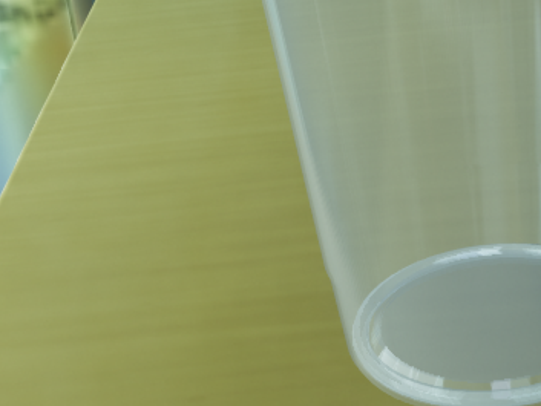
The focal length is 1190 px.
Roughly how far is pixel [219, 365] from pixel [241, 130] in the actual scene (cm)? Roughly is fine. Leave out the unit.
12
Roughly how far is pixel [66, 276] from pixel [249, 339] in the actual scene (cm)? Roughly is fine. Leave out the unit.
6
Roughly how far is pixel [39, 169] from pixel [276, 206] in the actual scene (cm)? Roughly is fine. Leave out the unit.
8
